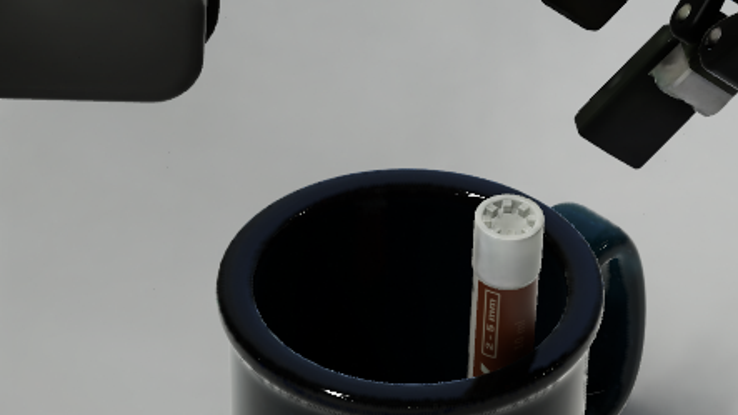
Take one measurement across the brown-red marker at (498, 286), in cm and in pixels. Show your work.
Actual size ≈ 1.7 cm
Opposite edges: (473, 285), (537, 289)
Size in the image = √((537 - 473)² + (289 - 285)²) = 64 px
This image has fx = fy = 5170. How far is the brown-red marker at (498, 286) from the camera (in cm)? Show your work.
Depth = focal length · actual size / size in the image = 5170 · 1.7 / 64 = 137.3 cm
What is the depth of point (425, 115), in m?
1.60
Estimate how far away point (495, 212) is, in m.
1.35
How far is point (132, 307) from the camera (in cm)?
151.7
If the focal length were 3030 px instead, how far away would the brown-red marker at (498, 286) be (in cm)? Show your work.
Depth = focal length · actual size / size in the image = 3030 · 1.7 / 64 = 80.5 cm
